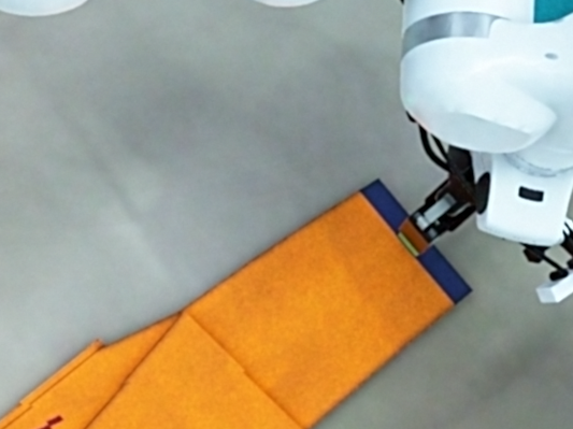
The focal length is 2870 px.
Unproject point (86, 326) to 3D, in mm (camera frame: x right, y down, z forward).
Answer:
(-156, 87, 2245)

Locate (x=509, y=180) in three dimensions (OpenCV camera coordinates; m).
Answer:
(0.167, -0.026, 2.158)

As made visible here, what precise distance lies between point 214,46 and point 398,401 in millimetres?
335

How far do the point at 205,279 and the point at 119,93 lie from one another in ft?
0.562

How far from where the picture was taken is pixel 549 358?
7.836ft

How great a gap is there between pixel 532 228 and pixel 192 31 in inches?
15.14

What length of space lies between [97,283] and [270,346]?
0.485 feet

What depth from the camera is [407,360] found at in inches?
92.04

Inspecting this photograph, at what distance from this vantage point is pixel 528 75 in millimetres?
2054

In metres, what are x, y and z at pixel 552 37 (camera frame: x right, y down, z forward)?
(0.190, -0.127, 2.055)

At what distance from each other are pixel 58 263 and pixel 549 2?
1.770ft

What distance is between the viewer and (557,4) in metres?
2.528

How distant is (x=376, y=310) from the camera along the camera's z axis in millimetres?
2340

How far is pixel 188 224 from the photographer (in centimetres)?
231.5

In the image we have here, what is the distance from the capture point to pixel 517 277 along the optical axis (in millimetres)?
2409

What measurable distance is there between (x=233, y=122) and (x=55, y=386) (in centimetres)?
29.8

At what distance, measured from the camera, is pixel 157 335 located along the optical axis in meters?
2.253

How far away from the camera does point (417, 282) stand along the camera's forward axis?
2365 millimetres
